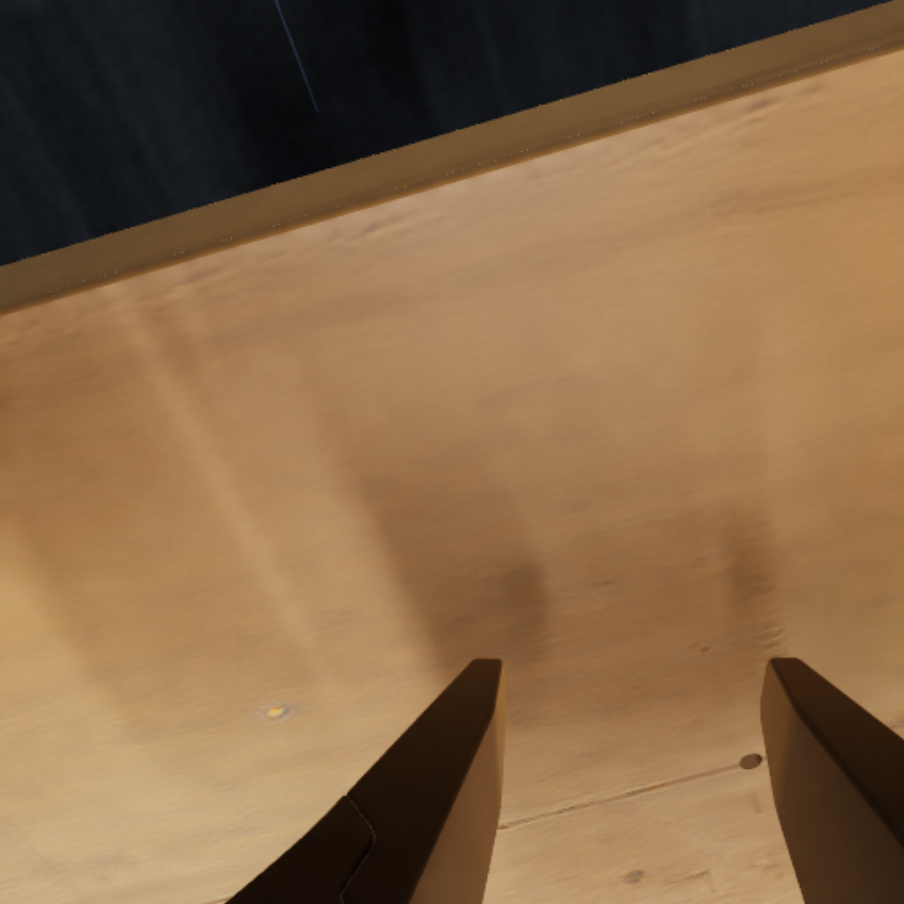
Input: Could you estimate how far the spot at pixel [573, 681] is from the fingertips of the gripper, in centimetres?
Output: About 7.1 centimetres.
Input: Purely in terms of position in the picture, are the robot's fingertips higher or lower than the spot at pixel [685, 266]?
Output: Lower.
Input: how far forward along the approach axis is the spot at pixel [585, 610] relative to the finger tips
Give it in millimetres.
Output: About 50 millimetres.
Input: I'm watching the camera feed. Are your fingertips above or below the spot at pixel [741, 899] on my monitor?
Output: Above.
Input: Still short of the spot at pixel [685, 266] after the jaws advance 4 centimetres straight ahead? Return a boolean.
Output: True
